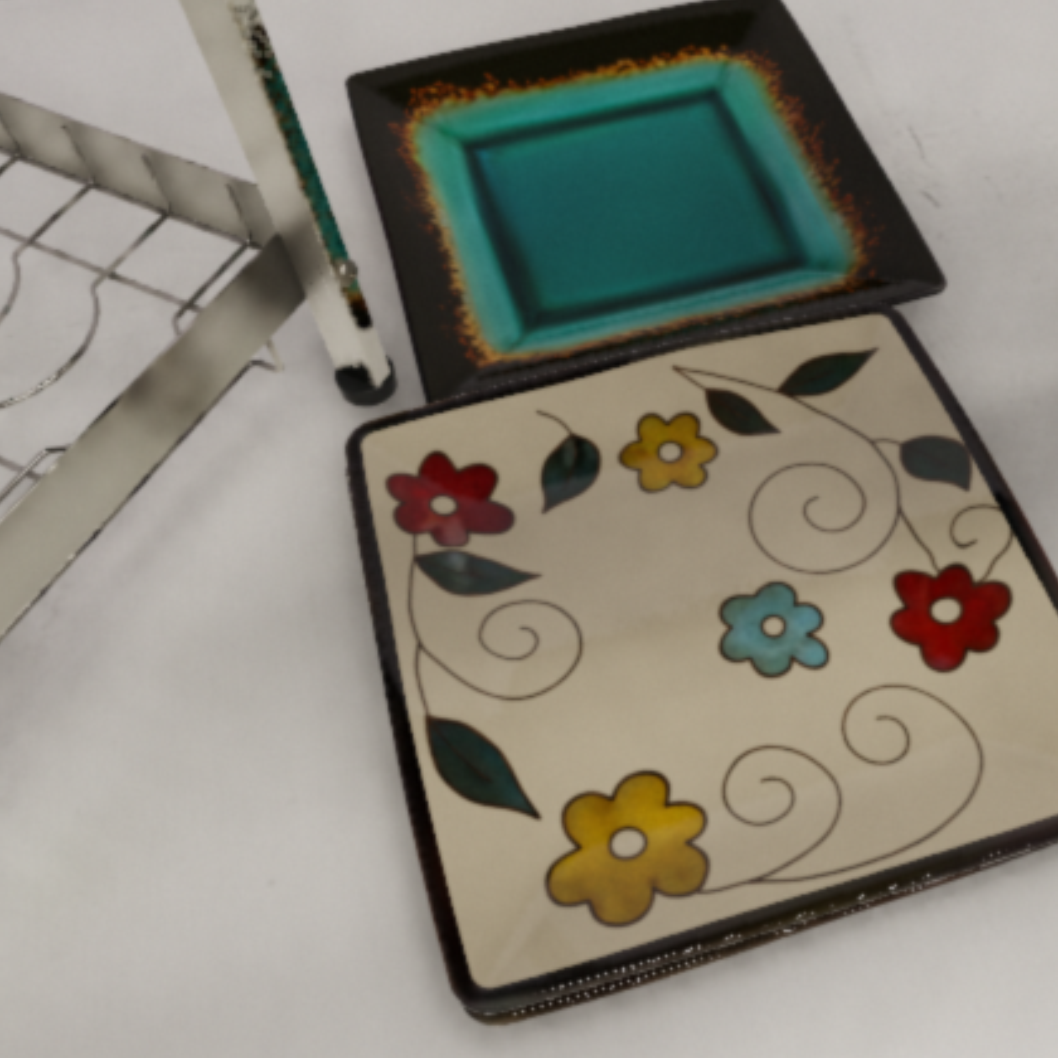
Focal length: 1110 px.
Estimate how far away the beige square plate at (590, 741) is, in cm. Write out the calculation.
Physical size ~ 21.6 cm
Opposite edges: (390, 729), (1040, 544)
Apparent size = sqrt((1040 - 390)**2 + (729 - 544)**2) = 676 px
Distance from the camera = focal length * physical size / apparent size = 1110 * 21.6 / 676 = 35.5 cm
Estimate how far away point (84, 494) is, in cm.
34.1
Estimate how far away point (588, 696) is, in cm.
35.2
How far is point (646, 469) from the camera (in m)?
0.396
